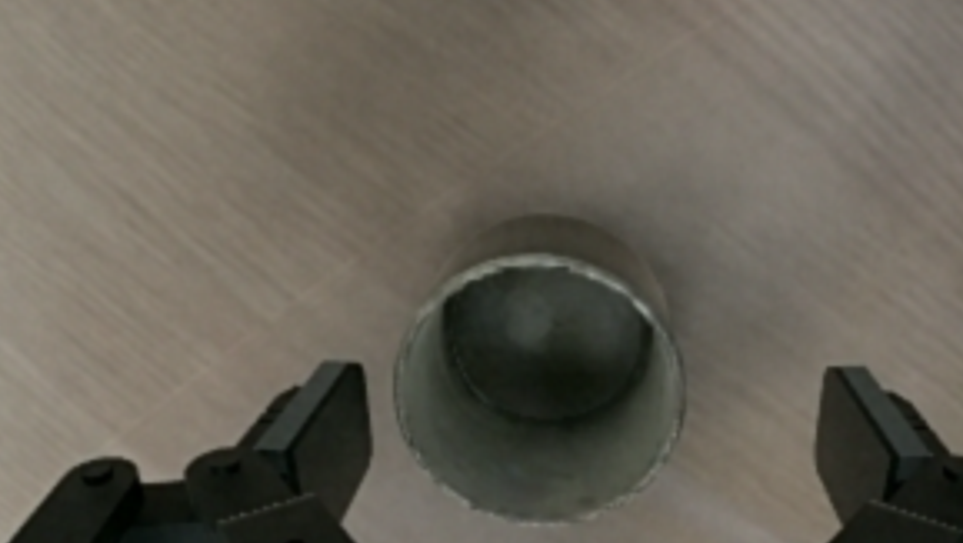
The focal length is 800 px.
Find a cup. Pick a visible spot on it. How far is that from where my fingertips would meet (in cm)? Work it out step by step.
Where the fingertips would meet: pixel (593, 400), depth ≈ 15.2 cm
Cup: pixel (568, 334), depth ≈ 18.8 cm
Ahead = object depth - fingertip depth = 18.8 - 15.2 = 3.6 cm
Right of the fingertips ≈ -0.6 cm
Down from the fingertips ≈ -1.0 cm
Total distance = √(ahead² + right² + down²) = √(3.6² + (-0.6)² + (-1.0)²) = 3.8 cm
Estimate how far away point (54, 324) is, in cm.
19.0
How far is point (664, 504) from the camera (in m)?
0.207
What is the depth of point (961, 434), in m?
0.204
